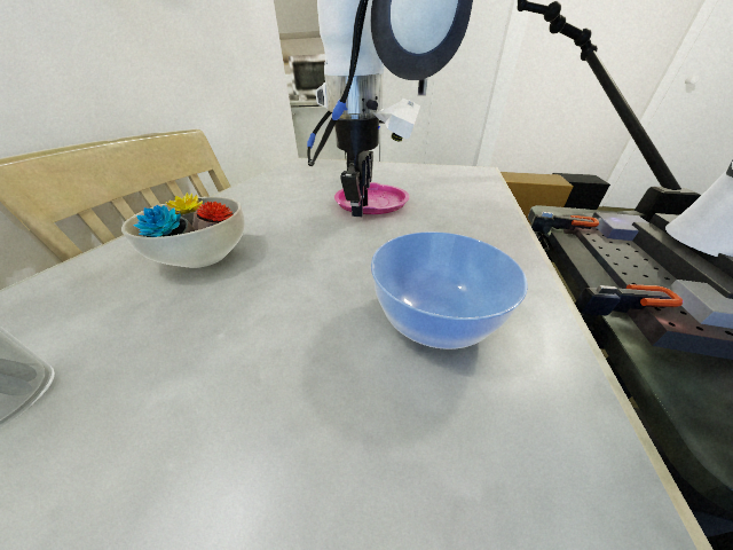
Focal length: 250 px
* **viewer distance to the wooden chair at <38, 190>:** 0.408 m
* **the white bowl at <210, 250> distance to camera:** 0.347 m
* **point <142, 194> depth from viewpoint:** 0.560 m
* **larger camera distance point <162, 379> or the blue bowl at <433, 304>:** The blue bowl at <433, 304>
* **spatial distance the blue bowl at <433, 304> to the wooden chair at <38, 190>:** 0.644 m
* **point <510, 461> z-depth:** 0.183 m
